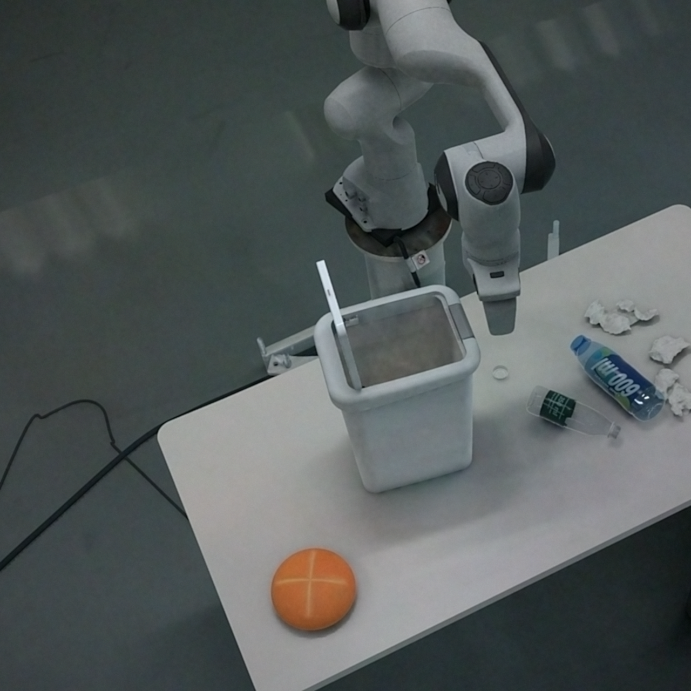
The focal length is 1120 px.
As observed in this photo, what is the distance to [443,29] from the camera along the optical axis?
67.36 inches

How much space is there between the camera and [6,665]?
9.073ft

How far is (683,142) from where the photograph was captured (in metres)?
3.522

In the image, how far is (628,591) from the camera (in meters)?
2.687

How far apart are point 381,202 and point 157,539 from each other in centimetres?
113.5

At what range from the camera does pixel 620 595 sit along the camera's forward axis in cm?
268.3

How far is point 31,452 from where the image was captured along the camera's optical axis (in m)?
3.129

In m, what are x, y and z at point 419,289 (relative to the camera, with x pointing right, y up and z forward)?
(0.126, 0.096, 1.903)

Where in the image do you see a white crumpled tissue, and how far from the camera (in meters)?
(658,349), 2.165 meters

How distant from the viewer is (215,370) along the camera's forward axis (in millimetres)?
3219

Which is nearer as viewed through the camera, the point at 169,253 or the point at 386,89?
the point at 386,89

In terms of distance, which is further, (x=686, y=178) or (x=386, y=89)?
(x=686, y=178)

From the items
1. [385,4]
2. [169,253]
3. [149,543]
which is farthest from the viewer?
[169,253]

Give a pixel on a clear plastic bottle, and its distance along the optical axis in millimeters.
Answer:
(573,419), 2065 millimeters

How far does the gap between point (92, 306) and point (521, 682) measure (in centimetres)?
169.6

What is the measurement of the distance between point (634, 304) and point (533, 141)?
2.178 ft

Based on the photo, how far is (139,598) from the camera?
2.829 m

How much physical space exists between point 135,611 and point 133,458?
0.452 metres

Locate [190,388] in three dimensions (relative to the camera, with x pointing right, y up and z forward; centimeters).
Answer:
(-44.0, -12.4, 319.2)

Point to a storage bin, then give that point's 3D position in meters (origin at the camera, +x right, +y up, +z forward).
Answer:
(393, 345), at (0.085, 0.000, 1.998)
